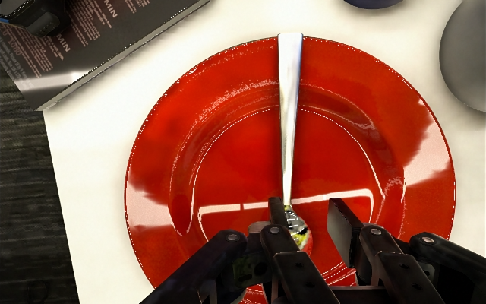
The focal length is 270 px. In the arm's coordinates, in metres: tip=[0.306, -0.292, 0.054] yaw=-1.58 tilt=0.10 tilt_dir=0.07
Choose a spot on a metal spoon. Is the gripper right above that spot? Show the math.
Metal spoon: pixel (290, 89)
Going straight down, the gripper lands at: (290, 187)
Offset right in the picture ≈ -0.003 m
Offset up in the picture ≈ 0.075 m
Picture right, in the arm's axes = (cos(yaw), sin(yaw)) = (cos(-1.58), sin(-1.58)) = (-0.009, -1.000)
Picture up, in the arm's axes = (-sin(yaw), cos(yaw)) = (1.000, -0.009)
Move = offset right × picture right + offset up × picture up = -0.003 × (-0.009, -1.000) + 0.075 × (1.000, -0.009) = (0.075, 0.002) m
New position = tip + move = (0.306, -0.292) + (0.075, 0.002) = (0.381, -0.290) m
Length of the move = √(0.075² + 0.002²) = 0.075 m
Lined up (within 0.02 m)? 0.075 ≥ 0.02, so no
